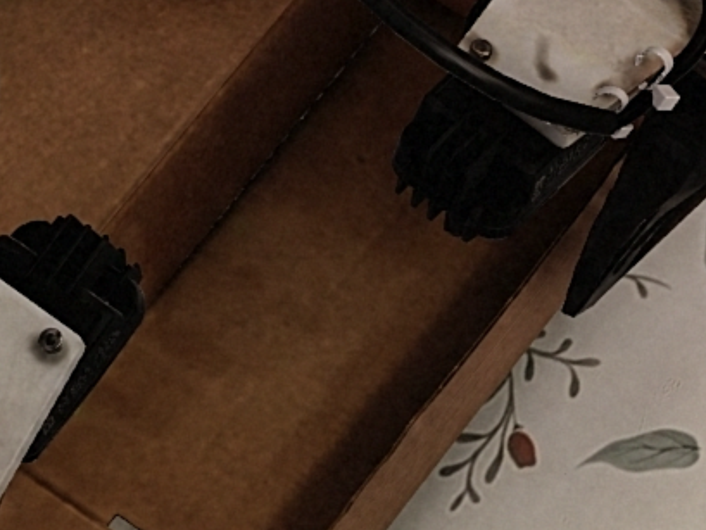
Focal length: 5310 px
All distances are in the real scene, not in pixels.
The direct distance between pixel x=672, y=275 and pixel x=16, y=297 works out to 0.9 ft.
The image puts pixel x=611, y=389 at a depth of 4.7 ft.
Pixel x=16, y=297 is at a depth of 4.0 ft.
The camera is separated from pixel x=672, y=275 by 4.7 ft.
Pixel x=240, y=237 is at a depth of 4.7 ft.
